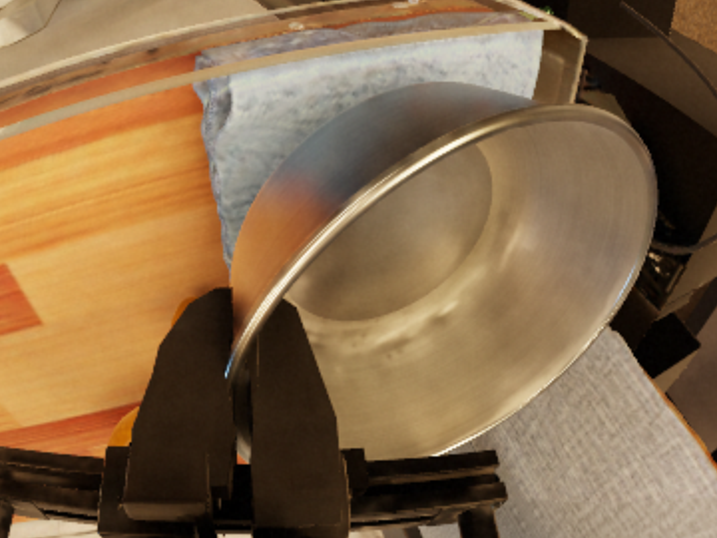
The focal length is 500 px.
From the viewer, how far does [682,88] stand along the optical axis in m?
0.305

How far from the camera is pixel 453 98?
0.088 meters

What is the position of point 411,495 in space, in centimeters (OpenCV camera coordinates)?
(1.0, 3.9, 8.1)

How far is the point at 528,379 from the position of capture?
157 millimetres

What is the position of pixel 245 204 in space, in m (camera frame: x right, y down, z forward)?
(-0.030, -0.018, 0.133)

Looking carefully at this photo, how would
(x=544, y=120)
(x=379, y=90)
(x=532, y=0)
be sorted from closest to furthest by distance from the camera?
1. (x=544, y=120)
2. (x=379, y=90)
3. (x=532, y=0)

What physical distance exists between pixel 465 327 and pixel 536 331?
25 mm

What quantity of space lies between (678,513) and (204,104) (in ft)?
0.771

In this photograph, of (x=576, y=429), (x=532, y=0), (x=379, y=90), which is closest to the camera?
(x=379, y=90)

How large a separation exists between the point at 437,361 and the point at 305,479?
0.101 meters

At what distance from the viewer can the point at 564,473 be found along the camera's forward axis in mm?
248

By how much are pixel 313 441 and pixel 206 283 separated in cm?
9.7

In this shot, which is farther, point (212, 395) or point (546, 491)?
point (546, 491)

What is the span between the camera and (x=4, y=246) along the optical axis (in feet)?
0.389

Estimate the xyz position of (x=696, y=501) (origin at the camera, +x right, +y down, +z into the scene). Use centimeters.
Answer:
(14.2, 9.1, 15.8)

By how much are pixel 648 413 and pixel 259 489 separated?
17.7 cm

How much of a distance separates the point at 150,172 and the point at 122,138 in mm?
13

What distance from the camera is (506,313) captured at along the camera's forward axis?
16.4 cm

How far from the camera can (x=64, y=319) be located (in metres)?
0.146

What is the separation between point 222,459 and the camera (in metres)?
0.074

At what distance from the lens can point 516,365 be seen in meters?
0.159

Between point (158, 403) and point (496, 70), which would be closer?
point (158, 403)

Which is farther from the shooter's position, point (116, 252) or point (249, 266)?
point (116, 252)
